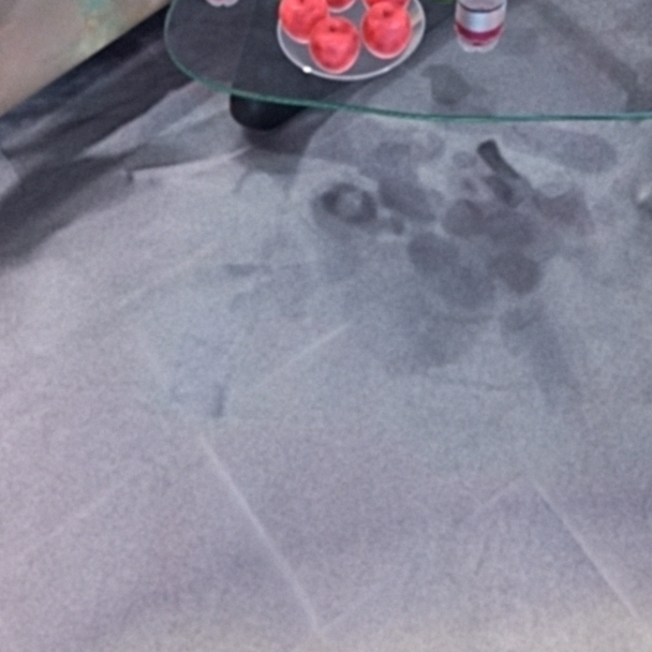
How much distance separates the camera from pixel (45, 210), in feet? 5.5
How much distance separates the camera from pixel (198, 510), in feet? 4.5
How much distance separates the camera from the red apple at (325, 43), in feet? 4.0
How much distance separates the camera from pixel (178, 405), in feet? 4.8
How much distance separates the camera from pixel (215, 411), in feet? 4.8
